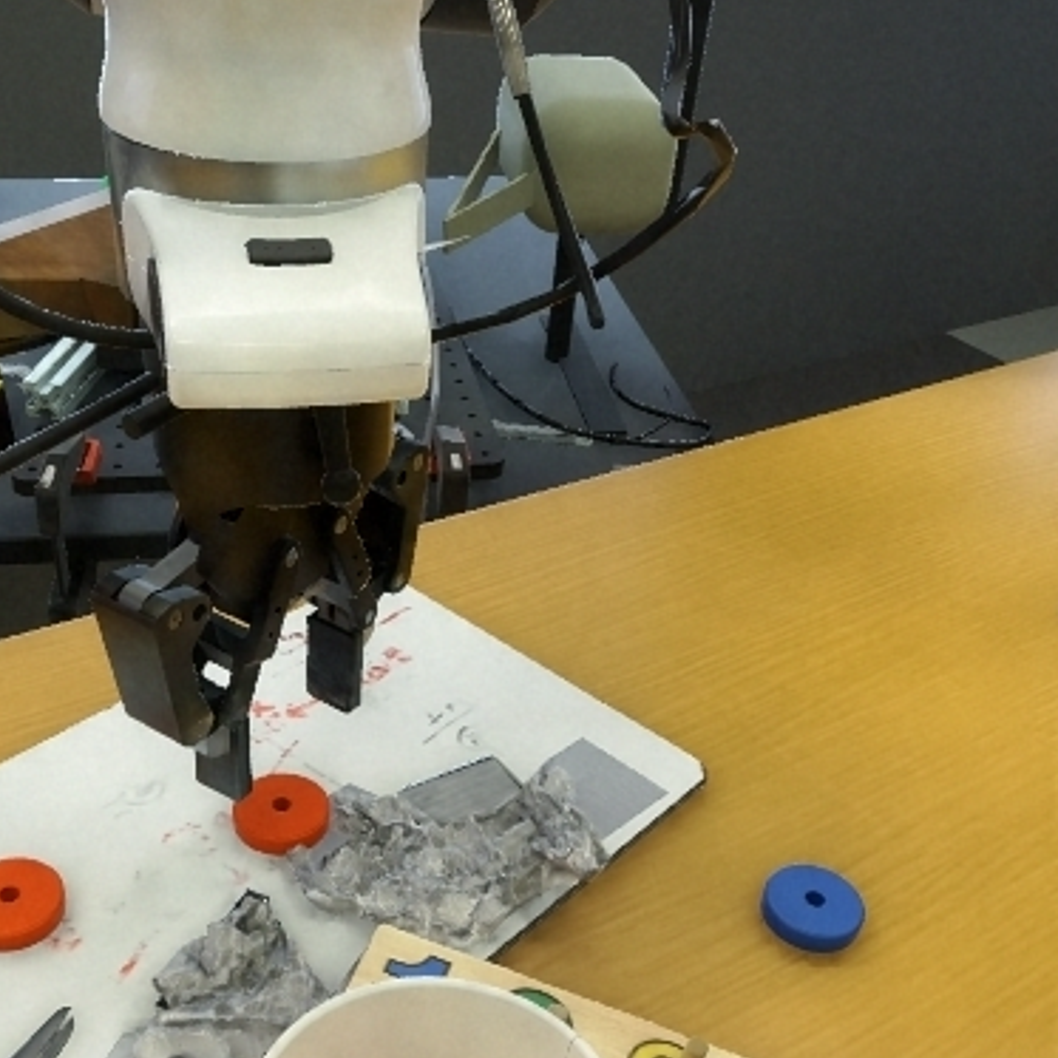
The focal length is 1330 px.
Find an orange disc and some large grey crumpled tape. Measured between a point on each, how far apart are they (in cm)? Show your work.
Orange disc: at (279, 821), depth ≈ 50.2 cm
Large grey crumpled tape: at (398, 877), depth ≈ 48.4 cm
Difference across the image ≈ 4.9 cm
Depth difference = 50.2 − 48.4 = 1.8 cm
Distance = √(difference across the image² + depth difference²) = √(4.9² + 1.8²) = 5.2 cm
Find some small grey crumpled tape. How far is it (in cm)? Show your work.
Position in the image: (211, 1008)
Edge pixels: (172, 1057), (290, 936)
Apparent size = √((290 − 172)² + (1057 − 936)²) = 169 px
Physical size ≈ 5.8 cm
Depth = focal length × physical size ÷ apparent size = 1330 × 5.8 ÷ 169 = 45.6 cm
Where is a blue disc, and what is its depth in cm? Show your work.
Position in the image: (829, 923)
Edge pixels: (763, 892), (861, 924)
Apparent size = √((861 − 763)² + (924 − 892)²) = 103 px
Physical size ≈ 3.7 cm
Depth = focal length × physical size ÷ apparent size = 1330 × 3.7 ÷ 103 = 47.8 cm
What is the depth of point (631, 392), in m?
0.950
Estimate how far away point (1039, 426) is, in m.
0.847
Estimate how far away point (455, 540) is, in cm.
70.0
